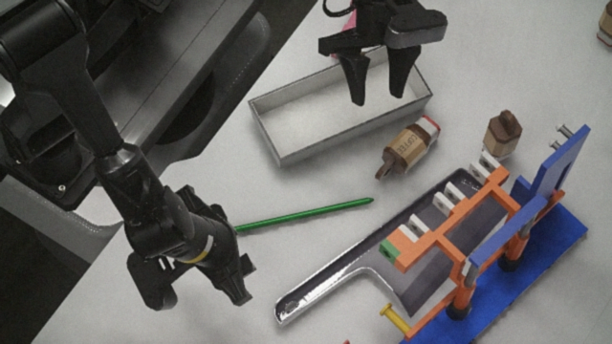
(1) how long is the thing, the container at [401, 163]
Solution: 0.4 ft
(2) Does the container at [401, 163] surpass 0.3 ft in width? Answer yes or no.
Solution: no
